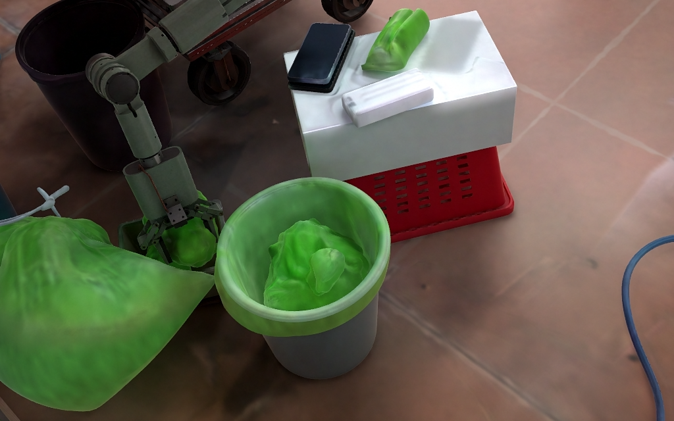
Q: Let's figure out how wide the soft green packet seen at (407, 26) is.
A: 6 cm
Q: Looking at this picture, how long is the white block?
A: 14 cm
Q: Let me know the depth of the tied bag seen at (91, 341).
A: 115 cm
